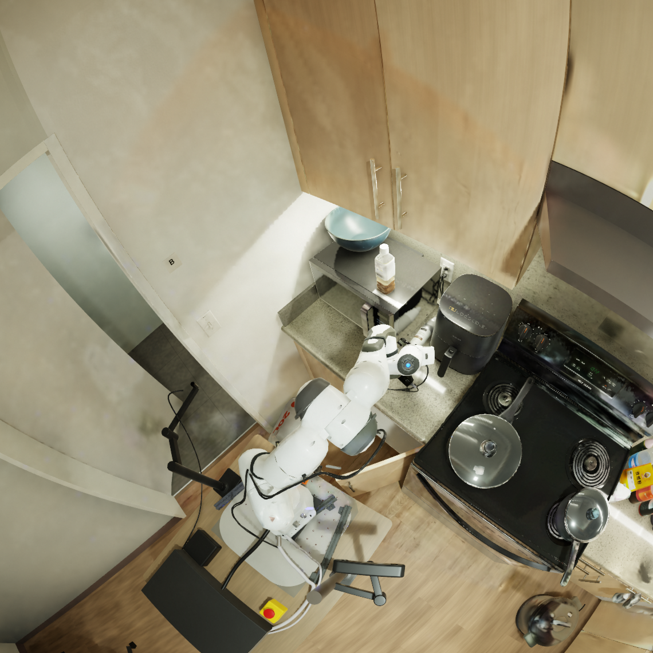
Question: Any idea how far the black air fryer located at (479, 310) is from the cabinet door located at (314, 52)?
Answer: Best guess: 0.997 m.

Question: Is the distance from the camera to the clear glass pan lid located at (495, 445) greater than the distance to the black air fryer located at (479, 310)? True or false?
Answer: false

Question: quick check: the oven door located at (469, 518) or the surface at (493, 608) closer to cam?
Answer: The oven door located at (469, 518) sits closer.

Question: camera to the surface at (471, 194) distance pls
Answer: Depth: 0.675 m.

Question: I'm wondering how far the surface at (493, 608) is from the bottle located at (643, 492).
Answer: Close to 1.153 m.

Question: what is distance of the surface at (592, 416) to the camera
Answer: Roughly 0.969 m from the viewpoint.

